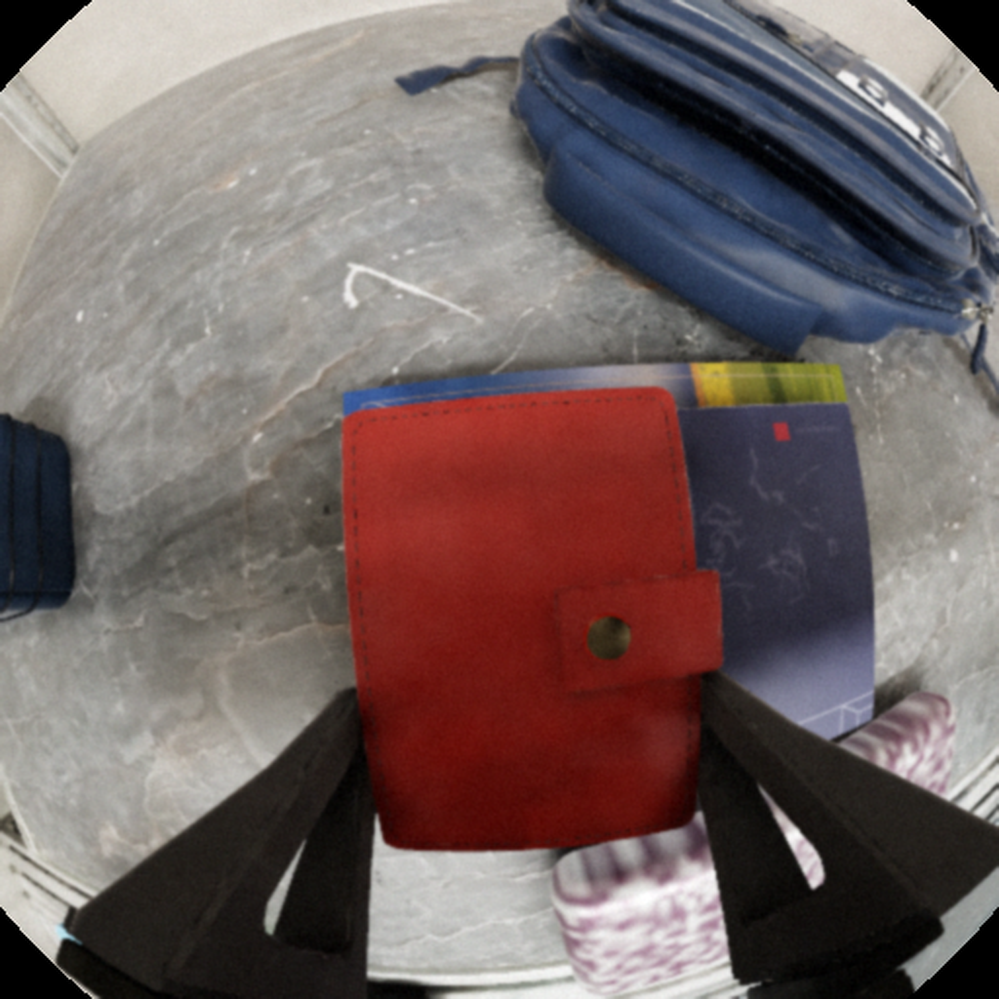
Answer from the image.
To be in line with the dark blue bag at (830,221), the fingertips should slide 0.148 m to the right.
In the gripper frame, the vertical correction needed to align with the dark blue bag is 0.139 m up.
The along-axis distance from the fingertips to the dark blue bag works out to 0.113 m.
